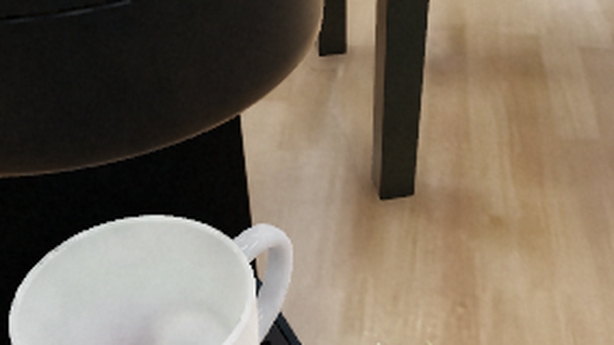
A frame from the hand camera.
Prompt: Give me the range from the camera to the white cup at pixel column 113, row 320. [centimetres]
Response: 27.6

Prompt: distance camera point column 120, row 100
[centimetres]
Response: 13.4

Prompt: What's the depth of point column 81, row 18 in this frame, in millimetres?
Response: 123

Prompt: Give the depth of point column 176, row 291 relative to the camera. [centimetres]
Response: 27.6

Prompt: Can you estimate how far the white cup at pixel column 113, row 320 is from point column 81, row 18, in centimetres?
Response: 17.5

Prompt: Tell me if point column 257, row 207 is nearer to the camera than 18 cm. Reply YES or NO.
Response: NO.

